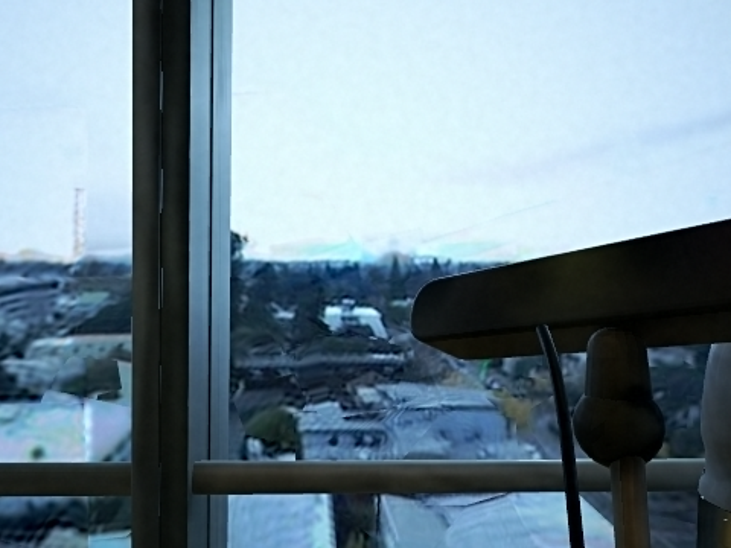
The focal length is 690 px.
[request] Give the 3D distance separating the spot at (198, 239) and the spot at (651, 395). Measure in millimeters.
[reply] The distance from the spot at (198, 239) to the spot at (651, 395) is 638 millimetres.
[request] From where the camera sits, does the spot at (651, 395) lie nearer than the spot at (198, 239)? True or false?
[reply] True
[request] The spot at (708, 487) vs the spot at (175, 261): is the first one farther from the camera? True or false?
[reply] False
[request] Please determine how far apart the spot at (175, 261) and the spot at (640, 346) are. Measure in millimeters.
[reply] A straight line from the spot at (175, 261) to the spot at (640, 346) would be 569 millimetres long.
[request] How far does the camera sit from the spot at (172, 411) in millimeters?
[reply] The estimated depth of the spot at (172, 411) from the camera is 730 millimetres.
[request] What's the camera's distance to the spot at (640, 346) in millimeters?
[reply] Measured from the camera, the spot at (640, 346) is 236 millimetres away.
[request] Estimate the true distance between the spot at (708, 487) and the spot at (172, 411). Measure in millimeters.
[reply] The real-world distance between the spot at (708, 487) and the spot at (172, 411) is approximately 507 millimetres.
